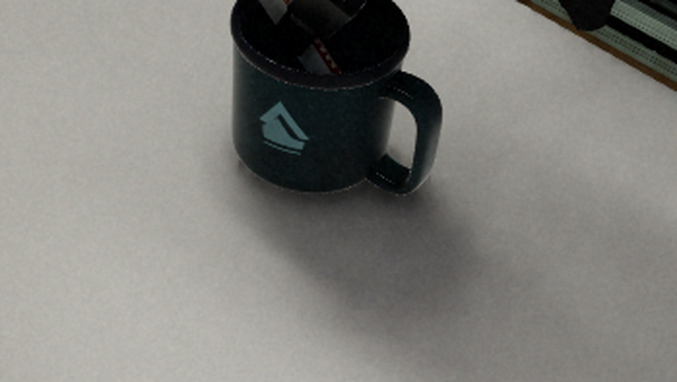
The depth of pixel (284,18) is five hundred seventy millimetres.
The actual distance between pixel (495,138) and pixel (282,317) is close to two hundred four millimetres.
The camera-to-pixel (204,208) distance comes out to five hundred eighty-eight millimetres.
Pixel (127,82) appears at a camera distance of six hundred sixty-one millimetres.
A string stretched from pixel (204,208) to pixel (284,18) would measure one hundred seventeen millimetres.
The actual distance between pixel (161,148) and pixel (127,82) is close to sixty-six millimetres.
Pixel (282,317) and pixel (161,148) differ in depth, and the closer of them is pixel (282,317).
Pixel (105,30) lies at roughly six hundred ninety-seven millimetres from the camera.
